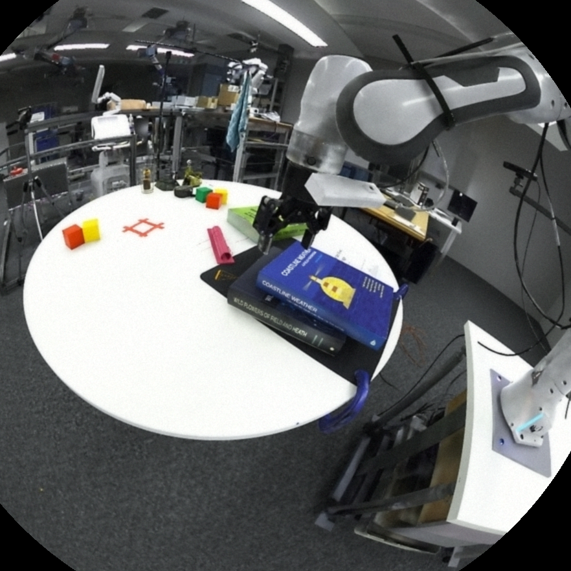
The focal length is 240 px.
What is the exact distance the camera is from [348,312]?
417 mm

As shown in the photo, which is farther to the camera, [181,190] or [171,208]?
[181,190]

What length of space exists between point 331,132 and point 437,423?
75.4 cm

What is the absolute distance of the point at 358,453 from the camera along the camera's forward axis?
844 millimetres

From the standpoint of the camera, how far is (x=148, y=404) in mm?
278

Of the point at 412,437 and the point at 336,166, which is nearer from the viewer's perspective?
the point at 336,166

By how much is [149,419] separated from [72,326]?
24.2 cm

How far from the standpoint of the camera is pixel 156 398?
0.949 feet

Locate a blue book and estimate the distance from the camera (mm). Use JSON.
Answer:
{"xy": [325, 300], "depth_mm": 427}

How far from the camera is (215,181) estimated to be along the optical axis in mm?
1130

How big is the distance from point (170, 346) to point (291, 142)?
37.7 centimetres

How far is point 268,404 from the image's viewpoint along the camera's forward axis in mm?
335

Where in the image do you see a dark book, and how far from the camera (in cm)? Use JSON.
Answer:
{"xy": [281, 320], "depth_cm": 43.2}

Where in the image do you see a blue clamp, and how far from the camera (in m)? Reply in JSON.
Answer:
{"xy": [339, 421], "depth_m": 0.365}

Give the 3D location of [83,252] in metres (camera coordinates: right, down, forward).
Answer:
(-0.538, -0.087, 0.476)

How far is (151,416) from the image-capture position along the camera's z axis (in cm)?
26.5

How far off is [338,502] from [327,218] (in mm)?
1030

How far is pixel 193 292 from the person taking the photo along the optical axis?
1.574 feet

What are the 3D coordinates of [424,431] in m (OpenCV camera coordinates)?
(0.434, 0.446, 0.560)

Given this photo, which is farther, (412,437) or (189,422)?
(412,437)
